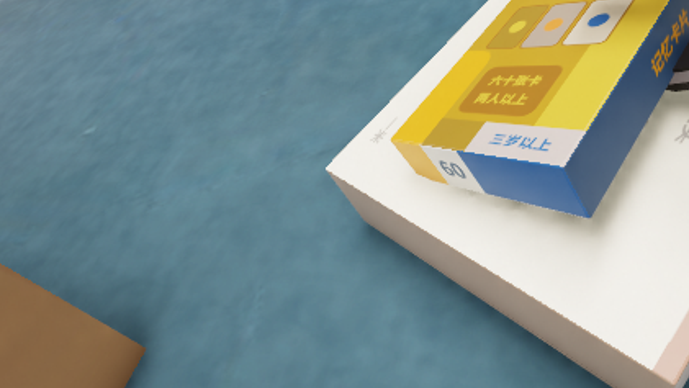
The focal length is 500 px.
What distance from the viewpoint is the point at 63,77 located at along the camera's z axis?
1.797 feet

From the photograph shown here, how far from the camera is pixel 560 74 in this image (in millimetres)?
163

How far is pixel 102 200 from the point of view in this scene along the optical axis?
395 mm

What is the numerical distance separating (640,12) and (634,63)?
2.8cm

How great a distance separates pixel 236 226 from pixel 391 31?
0.182m

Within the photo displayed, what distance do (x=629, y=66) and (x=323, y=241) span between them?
0.186 metres

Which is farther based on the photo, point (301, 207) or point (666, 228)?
point (301, 207)

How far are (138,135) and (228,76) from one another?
82 millimetres

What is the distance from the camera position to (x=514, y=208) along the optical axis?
0.187m

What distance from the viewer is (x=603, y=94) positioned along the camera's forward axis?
0.467 ft

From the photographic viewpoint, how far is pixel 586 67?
15.6cm

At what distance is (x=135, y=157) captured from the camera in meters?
0.411

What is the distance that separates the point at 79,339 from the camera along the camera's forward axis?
0.262 metres

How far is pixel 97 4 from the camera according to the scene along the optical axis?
638 millimetres

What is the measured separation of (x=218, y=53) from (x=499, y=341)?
1.167 feet

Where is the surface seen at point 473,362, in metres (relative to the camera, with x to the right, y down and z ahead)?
(0.057, 0.072, 0.211)

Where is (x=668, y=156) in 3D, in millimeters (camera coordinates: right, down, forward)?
(124, -14, 169)

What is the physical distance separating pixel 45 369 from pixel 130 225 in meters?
0.129

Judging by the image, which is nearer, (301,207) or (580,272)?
(580,272)

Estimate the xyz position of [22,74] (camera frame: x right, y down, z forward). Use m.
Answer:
(-0.324, -0.128, 0.591)
